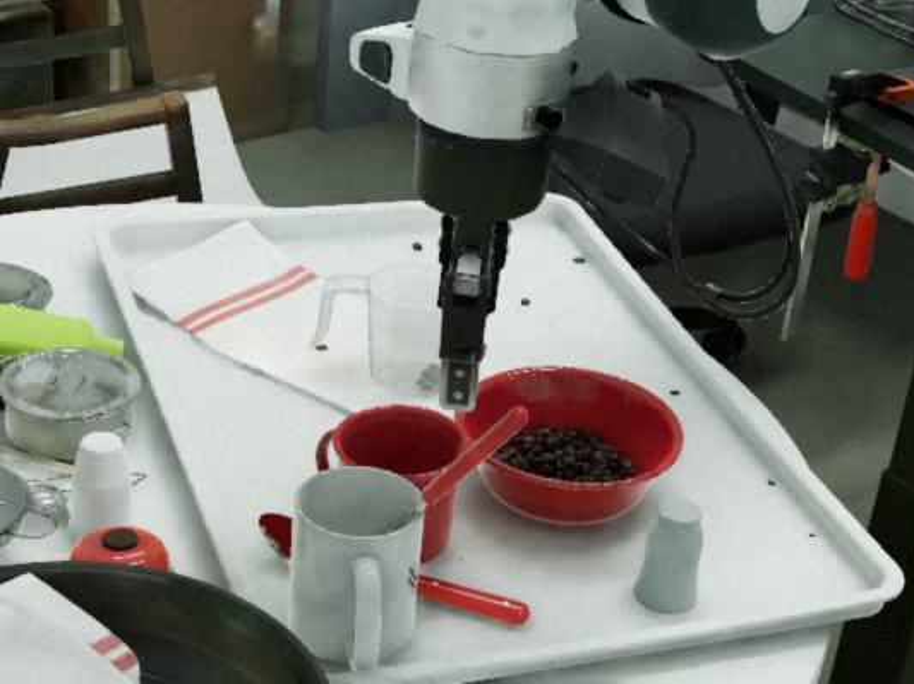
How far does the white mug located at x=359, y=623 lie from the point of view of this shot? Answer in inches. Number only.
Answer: 42.9
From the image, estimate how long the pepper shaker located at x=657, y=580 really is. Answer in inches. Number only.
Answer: 3.1
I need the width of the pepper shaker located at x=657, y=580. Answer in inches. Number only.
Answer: 1.5
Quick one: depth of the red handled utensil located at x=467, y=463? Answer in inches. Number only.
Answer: 43.7
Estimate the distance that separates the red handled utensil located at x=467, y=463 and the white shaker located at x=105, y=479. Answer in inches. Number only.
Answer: 10.6
